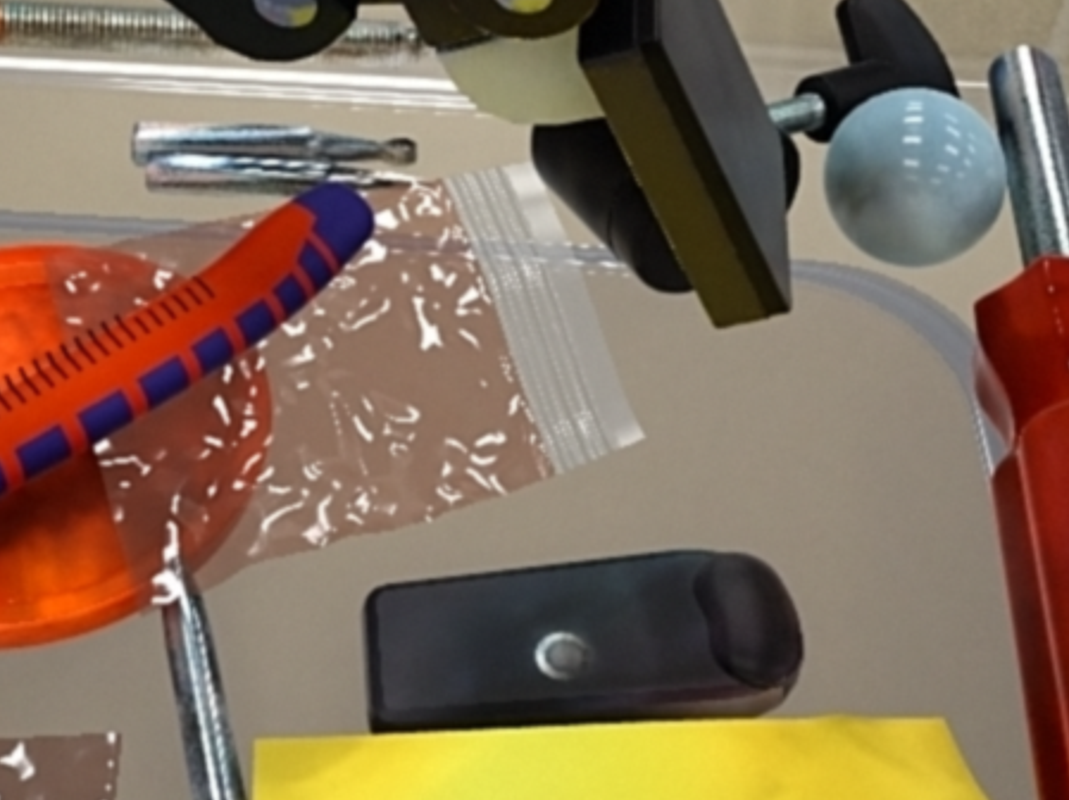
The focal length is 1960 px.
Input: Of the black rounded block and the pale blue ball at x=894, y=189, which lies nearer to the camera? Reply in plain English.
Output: The black rounded block is nearer the lens.
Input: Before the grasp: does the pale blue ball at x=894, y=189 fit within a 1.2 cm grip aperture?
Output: no
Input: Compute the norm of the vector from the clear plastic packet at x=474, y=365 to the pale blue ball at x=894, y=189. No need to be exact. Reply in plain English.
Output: approx 6 cm
